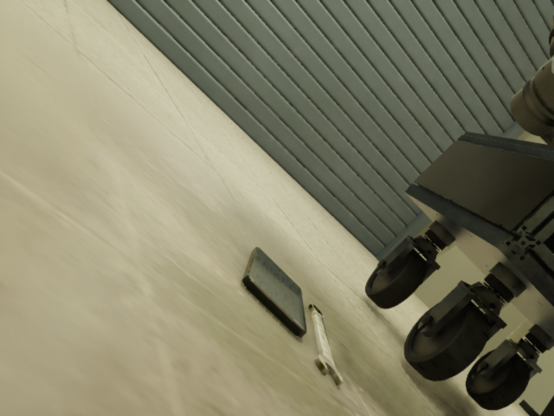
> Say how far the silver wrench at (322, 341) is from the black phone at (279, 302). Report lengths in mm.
~74 mm.
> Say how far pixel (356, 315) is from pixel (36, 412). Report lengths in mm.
~846 mm.
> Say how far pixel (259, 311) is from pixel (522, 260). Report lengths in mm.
~471 mm.
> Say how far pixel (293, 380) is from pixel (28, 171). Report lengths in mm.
~243 mm.
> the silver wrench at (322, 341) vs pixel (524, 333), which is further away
Pixel (524, 333).
